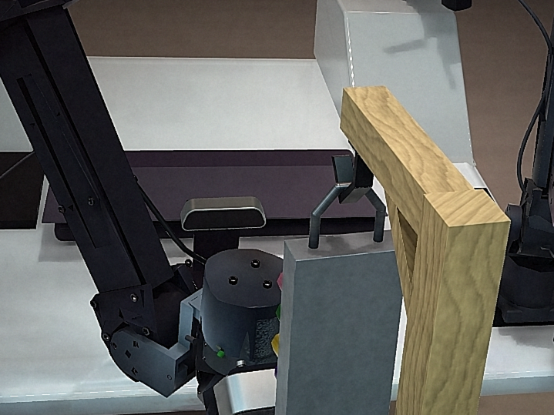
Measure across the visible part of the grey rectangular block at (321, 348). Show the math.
Real size ≈ 5.5 cm
Edge pixels: (278, 346), (396, 352)
Size in pixels = sqrt((396 - 278)^2 + (352 - 346)^2) = 118 px
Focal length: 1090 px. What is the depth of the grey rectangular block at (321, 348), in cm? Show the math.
Distance from the camera = focal length * real size / size in pixels = 1090 * 5.5 / 118 = 50.8 cm
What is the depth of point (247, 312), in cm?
65.8
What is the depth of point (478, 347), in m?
0.374
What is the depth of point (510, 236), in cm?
102.0
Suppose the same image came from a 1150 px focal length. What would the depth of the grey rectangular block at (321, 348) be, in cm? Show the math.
Distance from the camera = focal length * real size / size in pixels = 1150 * 5.5 / 118 = 53.6 cm
